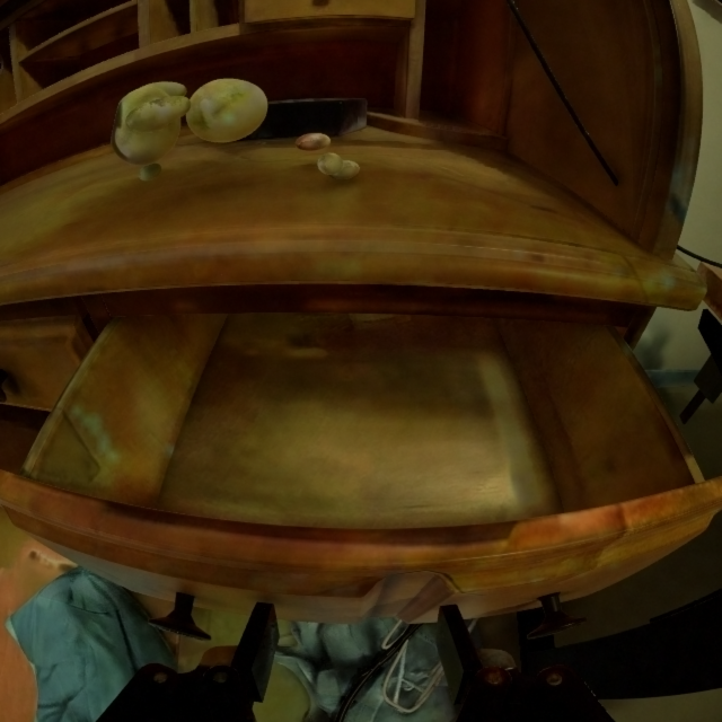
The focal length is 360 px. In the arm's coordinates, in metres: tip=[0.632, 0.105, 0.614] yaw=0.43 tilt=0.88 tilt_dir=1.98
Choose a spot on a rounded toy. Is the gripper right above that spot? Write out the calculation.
Rounded toy: pixel (218, 109)
Spot straight below the gripper: (353, 652)
Gap right in the picture ≈ -0.071 m
Gap up in the picture ≈ 0.164 m
Picture right, in the arm's axes = (cos(yaw), sin(yaw)) = (cos(0.43), sin(0.43)) = (0.909, 0.417)
Picture up, in the arm's axes = (-sin(yaw), cos(yaw)) = (-0.417, 0.909)
Move = gap right × picture right + gap up × picture up = -0.071 × (0.909, 0.417) + 0.164 × (-0.417, 0.909) = (-0.133, 0.119) m
New position = tip + move = (0.632, 0.105) + (-0.133, 0.119) = (0.499, 0.224) m
Length of the move = √((-0.133)² + 0.119²) = 0.178 m
Lined up (within 0.02 m)? 0.178 ≥ 0.02, so no
